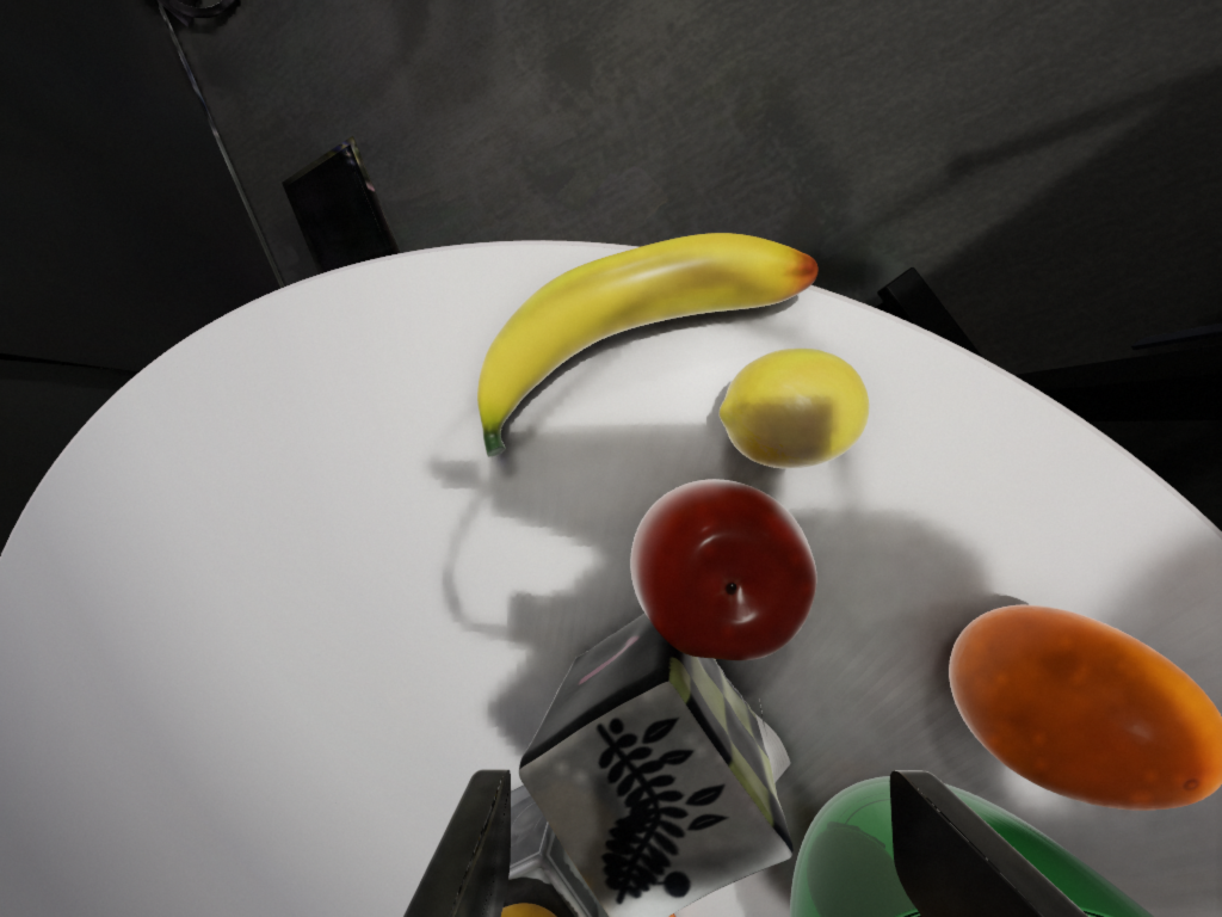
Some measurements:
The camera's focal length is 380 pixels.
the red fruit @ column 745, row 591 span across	71mm
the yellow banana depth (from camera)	165mm
